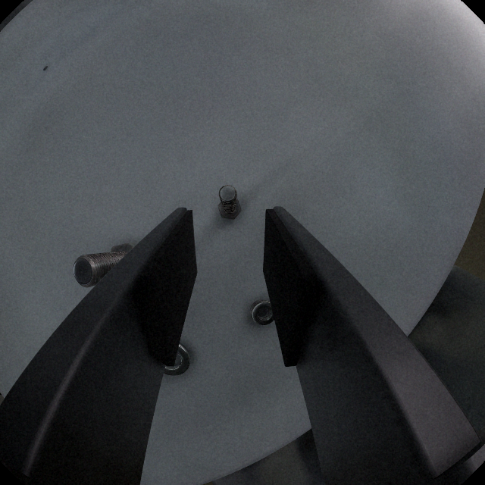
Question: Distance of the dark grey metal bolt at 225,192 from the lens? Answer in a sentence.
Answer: That's 11.5cm.

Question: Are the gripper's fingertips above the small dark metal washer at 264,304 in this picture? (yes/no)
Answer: Yes.

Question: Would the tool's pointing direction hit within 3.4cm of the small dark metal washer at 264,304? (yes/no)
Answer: no

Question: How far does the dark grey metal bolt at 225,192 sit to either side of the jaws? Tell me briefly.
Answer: Close to 0.3cm to the left.

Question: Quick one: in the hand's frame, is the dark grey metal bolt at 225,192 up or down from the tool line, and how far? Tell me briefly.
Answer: About 1.5cm up.

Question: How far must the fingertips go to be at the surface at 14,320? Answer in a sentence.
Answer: It's 31.0cm.

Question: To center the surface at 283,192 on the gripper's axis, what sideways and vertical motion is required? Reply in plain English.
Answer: 4.1cm to the right and 0.5cm up in the end effector's frame.

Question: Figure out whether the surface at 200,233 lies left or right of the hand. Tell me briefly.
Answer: The surface at 200,233? left.

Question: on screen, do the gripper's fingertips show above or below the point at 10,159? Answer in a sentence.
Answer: In the photo, the gripper's fingertips are below the point at 10,159.

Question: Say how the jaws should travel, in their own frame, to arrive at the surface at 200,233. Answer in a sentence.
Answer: In the end effector's own frame, reaching the surface at 200,233 takes a move of 2.5cm to the left, 2.5cm down and 7.9cm forward.

